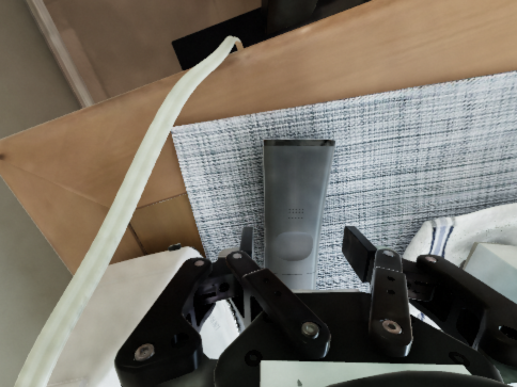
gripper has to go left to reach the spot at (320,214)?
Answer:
no
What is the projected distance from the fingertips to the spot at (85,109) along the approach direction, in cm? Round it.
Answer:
roughly 4 cm
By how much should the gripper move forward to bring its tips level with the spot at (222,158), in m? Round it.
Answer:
roughly 0.04 m
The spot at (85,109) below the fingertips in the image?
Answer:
no
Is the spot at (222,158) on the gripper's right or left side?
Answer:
left
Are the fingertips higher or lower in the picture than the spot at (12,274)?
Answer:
higher
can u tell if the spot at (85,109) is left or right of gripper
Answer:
left
